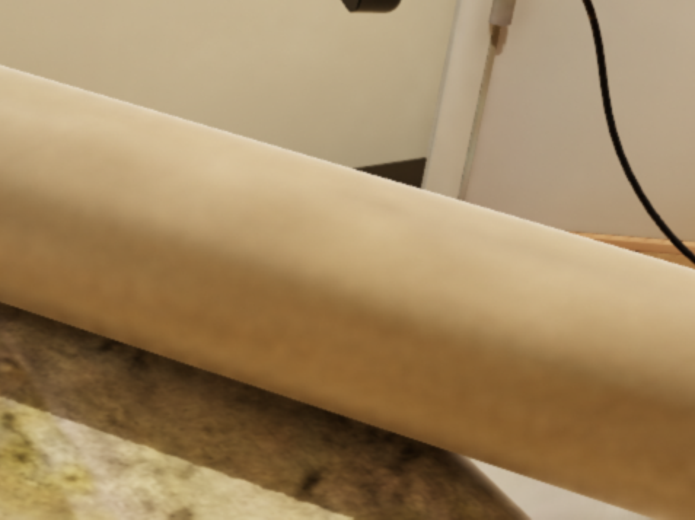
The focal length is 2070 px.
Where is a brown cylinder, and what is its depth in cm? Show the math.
Pixel: (258, 248)
Endpoints: (189, 365), (256, 140)
Size in pixels = sqrt((256 - 189)^2 + (365 - 140)^2) = 235 px
Real size: about 4.5 cm
Depth = focal length * real size / size in pixels = 2070 * 4.5 / 235 = 39.6 cm
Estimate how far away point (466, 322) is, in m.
0.368
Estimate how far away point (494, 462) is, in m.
0.380
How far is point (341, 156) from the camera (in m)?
2.170
